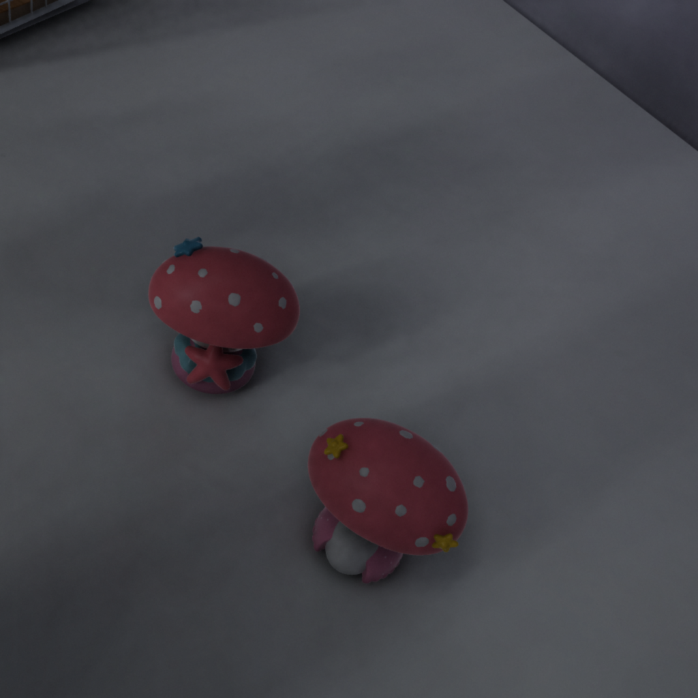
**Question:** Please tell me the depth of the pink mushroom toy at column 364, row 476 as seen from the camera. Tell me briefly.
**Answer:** Its depth is about 24.8 centimetres.

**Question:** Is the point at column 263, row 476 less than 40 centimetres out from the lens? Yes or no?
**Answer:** yes

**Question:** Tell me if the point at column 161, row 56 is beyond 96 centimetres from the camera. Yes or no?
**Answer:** no

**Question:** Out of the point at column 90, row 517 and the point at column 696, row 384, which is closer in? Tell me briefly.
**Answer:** The point at column 90, row 517 is the nearer one.

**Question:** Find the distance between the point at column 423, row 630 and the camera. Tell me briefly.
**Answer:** Maybe 27.6 centimetres.

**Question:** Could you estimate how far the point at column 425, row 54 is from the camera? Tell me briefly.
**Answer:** Close to 53.2 centimetres.

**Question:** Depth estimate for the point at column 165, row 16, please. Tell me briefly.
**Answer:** Its depth is about 48.6 centimetres.

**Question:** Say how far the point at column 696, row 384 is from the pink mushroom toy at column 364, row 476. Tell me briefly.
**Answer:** About 21.4 centimetres.

